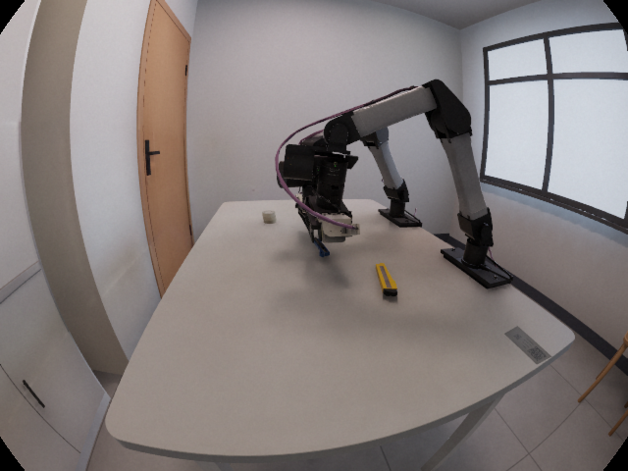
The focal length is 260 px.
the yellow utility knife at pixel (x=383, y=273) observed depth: 55.1 centimeters.
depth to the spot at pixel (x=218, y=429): 21.3 centimeters.
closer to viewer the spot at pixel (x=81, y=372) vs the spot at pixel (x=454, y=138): The spot at pixel (x=454, y=138).
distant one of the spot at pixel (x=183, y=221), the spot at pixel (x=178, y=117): The spot at pixel (x=183, y=221).
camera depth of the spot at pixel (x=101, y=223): 83.3 centimeters.
